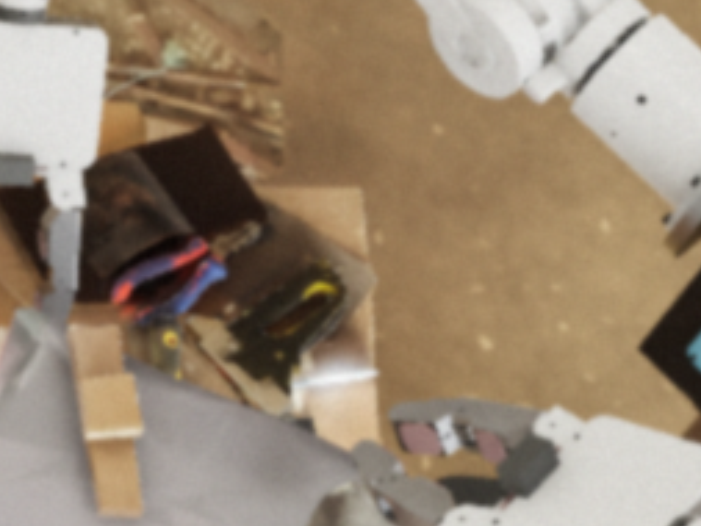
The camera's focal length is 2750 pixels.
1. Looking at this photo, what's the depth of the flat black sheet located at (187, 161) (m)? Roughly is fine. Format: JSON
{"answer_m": 2.7}
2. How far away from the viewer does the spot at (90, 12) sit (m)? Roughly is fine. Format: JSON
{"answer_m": 3.8}
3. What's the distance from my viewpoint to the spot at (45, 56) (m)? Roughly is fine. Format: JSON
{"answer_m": 2.4}
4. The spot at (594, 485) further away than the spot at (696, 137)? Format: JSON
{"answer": false}
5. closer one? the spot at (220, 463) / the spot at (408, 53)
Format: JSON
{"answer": "spot at (220, 463)"}
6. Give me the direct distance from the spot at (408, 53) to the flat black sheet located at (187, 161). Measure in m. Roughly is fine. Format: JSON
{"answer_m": 1.3}
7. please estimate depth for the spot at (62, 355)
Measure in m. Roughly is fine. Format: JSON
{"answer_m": 2.2}
